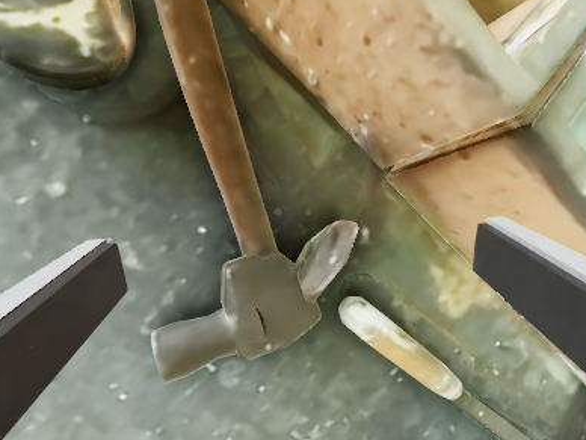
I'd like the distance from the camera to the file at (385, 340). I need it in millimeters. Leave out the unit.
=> 197
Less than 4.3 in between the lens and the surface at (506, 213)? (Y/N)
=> N
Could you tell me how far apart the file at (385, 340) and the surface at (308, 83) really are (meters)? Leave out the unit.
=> 0.154
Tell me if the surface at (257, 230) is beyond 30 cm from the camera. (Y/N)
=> N
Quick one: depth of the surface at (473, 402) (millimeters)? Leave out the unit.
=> 225
